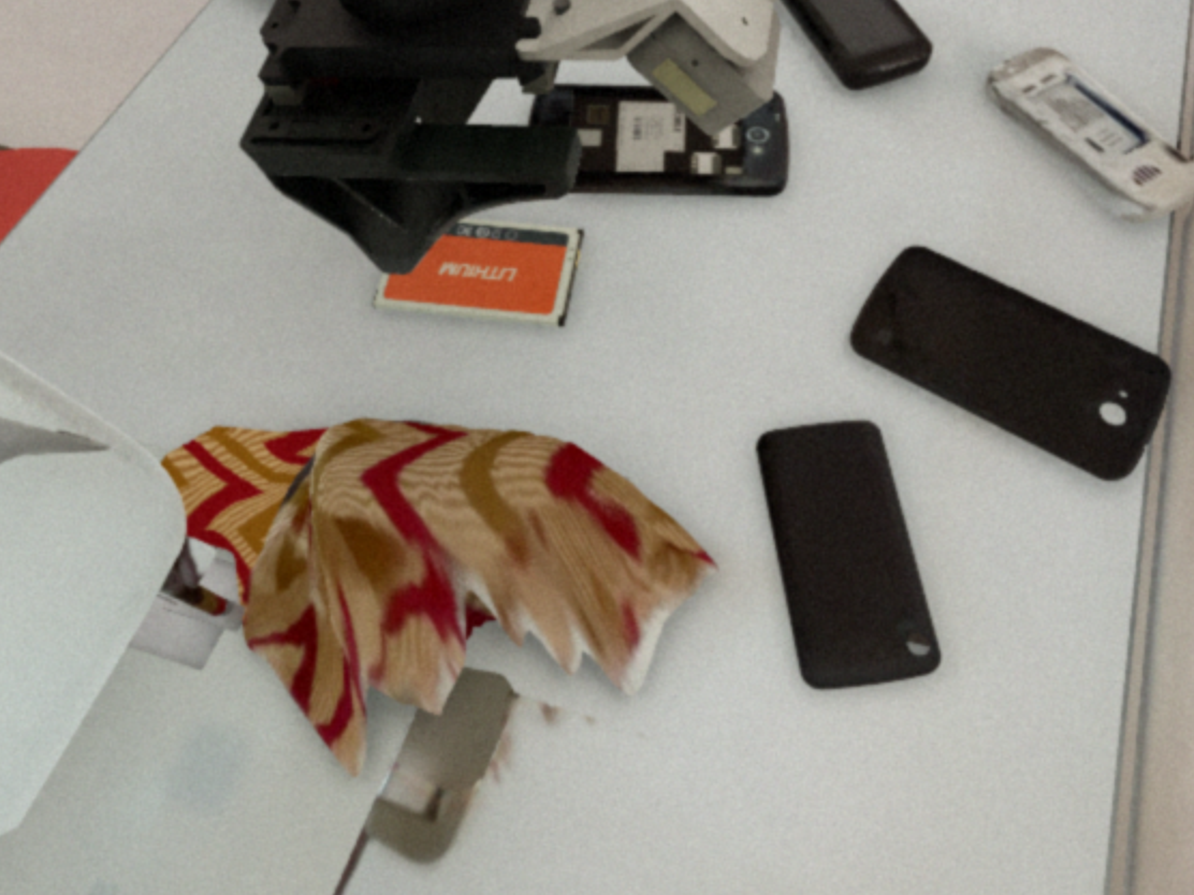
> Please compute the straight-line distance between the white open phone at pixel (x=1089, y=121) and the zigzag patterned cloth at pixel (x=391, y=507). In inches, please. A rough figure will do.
15
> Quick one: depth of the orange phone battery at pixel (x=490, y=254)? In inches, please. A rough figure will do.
15
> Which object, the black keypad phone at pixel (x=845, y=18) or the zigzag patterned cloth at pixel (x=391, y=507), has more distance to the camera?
black keypad phone
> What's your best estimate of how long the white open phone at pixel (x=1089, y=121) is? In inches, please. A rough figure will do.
5
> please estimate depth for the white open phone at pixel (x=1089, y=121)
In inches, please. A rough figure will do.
16
